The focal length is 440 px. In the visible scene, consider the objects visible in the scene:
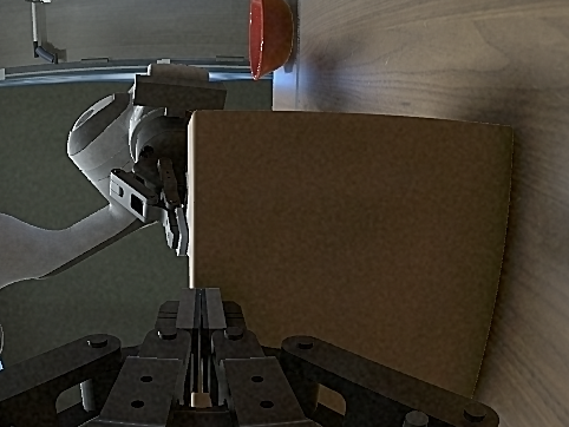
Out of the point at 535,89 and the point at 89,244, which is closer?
the point at 535,89

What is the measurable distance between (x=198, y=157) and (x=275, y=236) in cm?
4.3

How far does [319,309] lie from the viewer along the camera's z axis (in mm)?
179

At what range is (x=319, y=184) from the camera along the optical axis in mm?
171

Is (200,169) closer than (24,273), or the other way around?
(200,169)

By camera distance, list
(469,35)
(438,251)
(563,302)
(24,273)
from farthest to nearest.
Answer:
(24,273), (469,35), (438,251), (563,302)

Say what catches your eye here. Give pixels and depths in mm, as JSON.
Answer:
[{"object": "red bowl", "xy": [267, 51], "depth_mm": 627}]

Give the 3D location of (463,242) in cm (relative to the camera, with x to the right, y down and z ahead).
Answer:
(8.4, 1.3, 19.1)

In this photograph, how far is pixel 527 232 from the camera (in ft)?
0.606

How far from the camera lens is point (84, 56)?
176.9 cm

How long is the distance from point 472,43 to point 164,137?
286 millimetres

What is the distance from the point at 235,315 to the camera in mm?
138

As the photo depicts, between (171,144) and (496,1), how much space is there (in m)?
0.309

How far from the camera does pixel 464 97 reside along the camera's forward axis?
23.3 cm

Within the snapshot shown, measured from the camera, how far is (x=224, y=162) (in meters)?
0.162

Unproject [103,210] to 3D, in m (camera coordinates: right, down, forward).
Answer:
(-0.257, -0.005, 0.581)

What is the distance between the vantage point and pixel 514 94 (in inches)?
7.47

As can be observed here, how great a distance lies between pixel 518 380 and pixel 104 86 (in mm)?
2003
